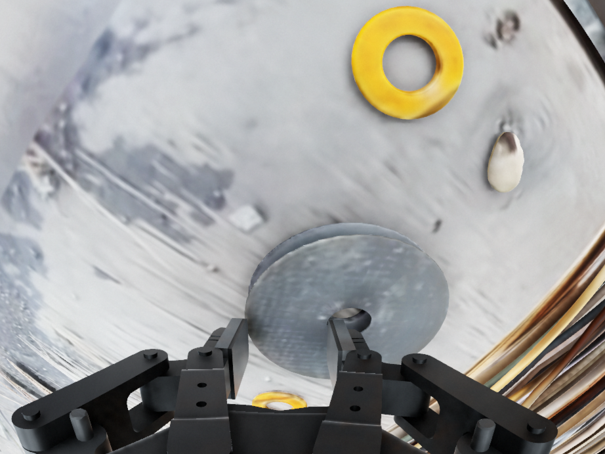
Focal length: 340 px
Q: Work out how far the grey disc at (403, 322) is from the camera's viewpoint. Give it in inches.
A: 5.9 in.
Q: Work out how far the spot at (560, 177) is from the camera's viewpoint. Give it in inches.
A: 4.9 in.
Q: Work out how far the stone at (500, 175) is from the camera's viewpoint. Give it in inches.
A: 4.5 in.
